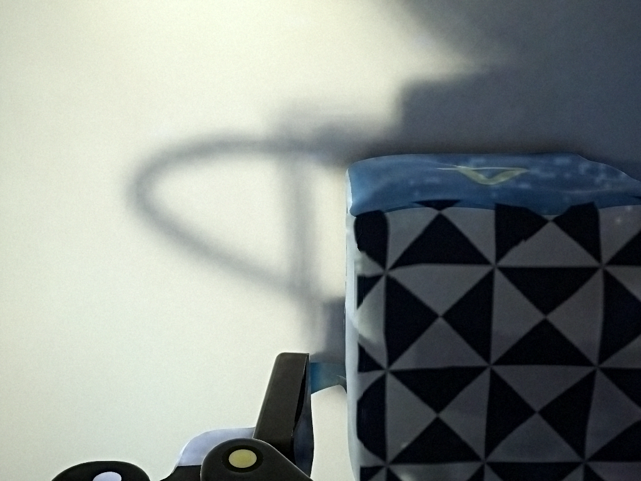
Question: Can you tell how far point (548, 377) is from the camera (m)?
Answer: 0.19

Question: How far would I have to move to get from point (636, 317) to point (143, 156) in a straight line (m)?
Answer: 0.16

Question: what is distance of point (143, 156) to the camera
In m, please.
Answer: 0.26

